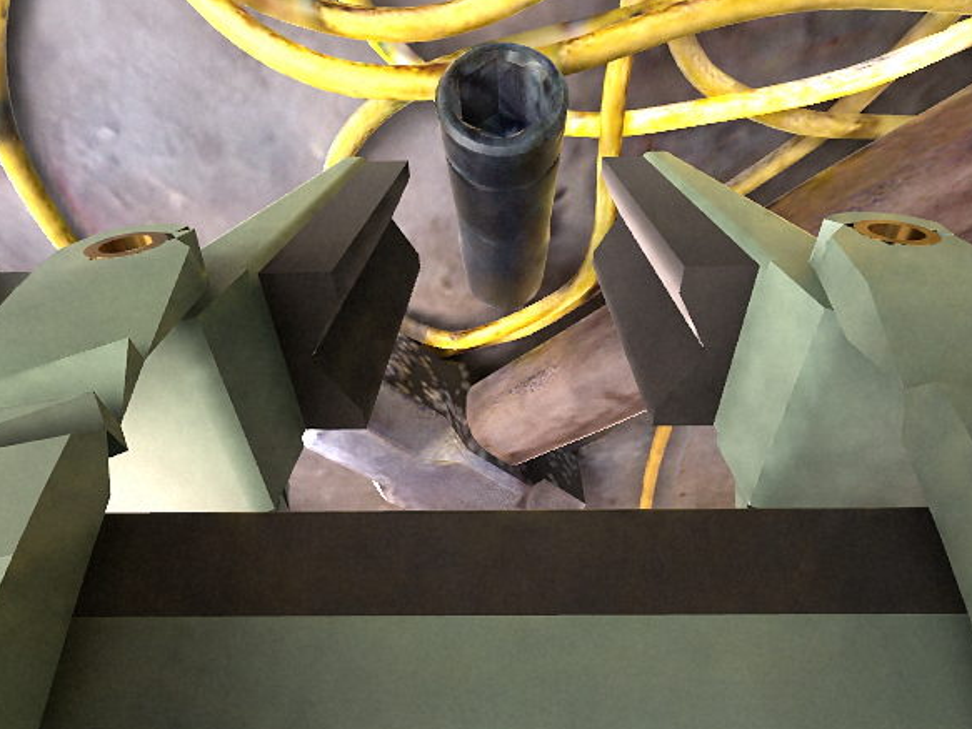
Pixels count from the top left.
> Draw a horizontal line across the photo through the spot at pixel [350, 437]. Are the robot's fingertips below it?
no
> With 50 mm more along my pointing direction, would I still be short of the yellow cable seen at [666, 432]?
yes
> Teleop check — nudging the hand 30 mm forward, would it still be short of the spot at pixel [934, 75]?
yes
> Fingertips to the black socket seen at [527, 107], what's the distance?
20 mm
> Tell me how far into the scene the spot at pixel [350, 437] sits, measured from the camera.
145 mm
